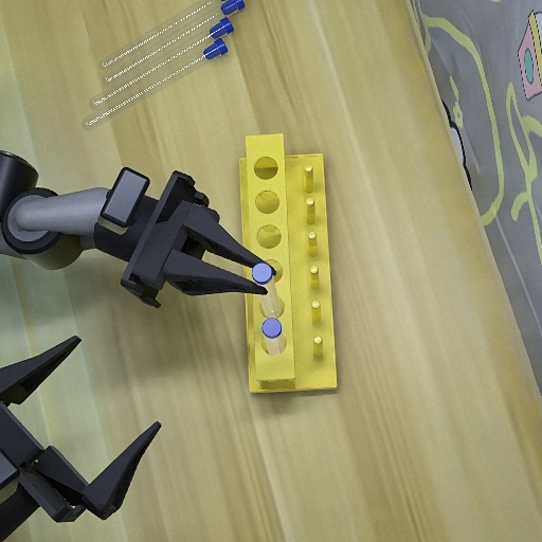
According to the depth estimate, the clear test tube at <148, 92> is 44.2 in from the camera.
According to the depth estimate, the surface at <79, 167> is 44.2 in from the camera.
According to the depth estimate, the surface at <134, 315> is 42.9 in from the camera.
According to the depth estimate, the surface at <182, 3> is 45.5 in from the camera.
